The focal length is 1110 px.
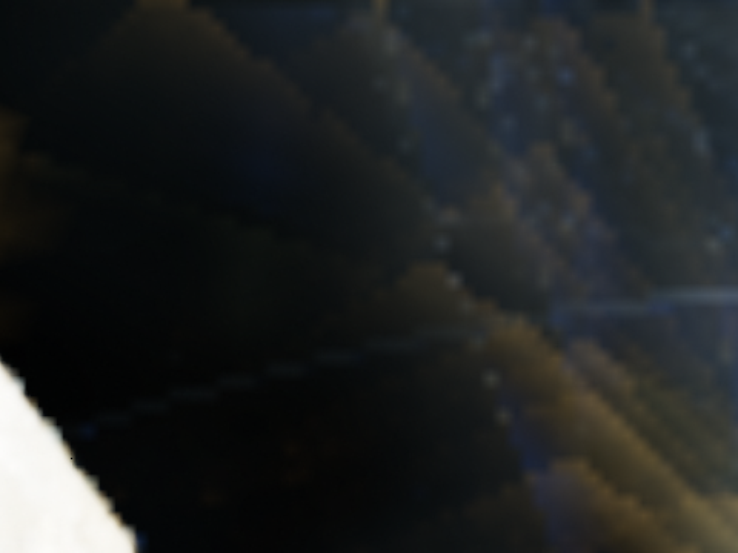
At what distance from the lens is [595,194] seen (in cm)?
61.9

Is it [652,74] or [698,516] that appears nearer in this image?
[652,74]

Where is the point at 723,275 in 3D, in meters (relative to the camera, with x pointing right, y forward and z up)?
(0.214, 0.676, 0.000)

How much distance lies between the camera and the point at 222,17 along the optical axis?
51.7 cm

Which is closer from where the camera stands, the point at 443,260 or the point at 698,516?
the point at 443,260

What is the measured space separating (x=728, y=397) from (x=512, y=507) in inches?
6.94

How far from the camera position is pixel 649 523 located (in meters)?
0.860

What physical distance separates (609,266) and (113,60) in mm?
311

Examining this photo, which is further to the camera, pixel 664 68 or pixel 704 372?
pixel 704 372

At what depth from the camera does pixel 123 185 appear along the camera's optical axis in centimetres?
57.8

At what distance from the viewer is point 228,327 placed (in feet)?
2.165

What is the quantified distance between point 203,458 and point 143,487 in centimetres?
5.1

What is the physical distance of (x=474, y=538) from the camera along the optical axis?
84.8cm

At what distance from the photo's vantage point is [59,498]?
70.2 centimetres

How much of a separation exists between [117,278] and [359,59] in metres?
0.192

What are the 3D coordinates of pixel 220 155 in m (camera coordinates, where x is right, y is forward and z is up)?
(-0.077, 0.572, 0.062)

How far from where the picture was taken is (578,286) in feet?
2.193

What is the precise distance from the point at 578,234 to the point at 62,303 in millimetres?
298

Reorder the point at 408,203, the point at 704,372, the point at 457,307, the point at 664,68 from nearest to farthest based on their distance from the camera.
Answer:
the point at 664,68
the point at 408,203
the point at 457,307
the point at 704,372

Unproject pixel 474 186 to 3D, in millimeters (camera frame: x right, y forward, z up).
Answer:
(57, 605, 49)

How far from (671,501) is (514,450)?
0.150 m

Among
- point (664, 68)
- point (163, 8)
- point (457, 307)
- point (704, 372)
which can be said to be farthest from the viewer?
point (704, 372)

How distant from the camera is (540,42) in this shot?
1.791 feet
